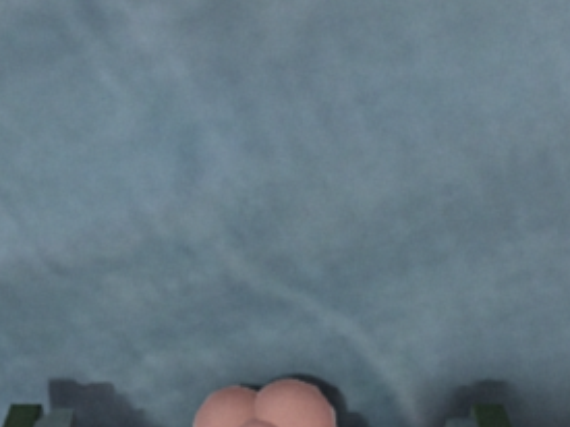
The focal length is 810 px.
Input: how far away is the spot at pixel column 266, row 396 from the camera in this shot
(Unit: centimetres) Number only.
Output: 9.4
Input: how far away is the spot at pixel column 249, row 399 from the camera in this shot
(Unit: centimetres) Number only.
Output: 9.5
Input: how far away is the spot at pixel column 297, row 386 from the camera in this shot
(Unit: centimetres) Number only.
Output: 9.4
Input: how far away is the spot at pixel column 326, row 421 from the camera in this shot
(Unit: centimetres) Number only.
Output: 9.3
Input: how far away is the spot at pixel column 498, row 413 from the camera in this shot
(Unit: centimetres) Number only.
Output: 9.0
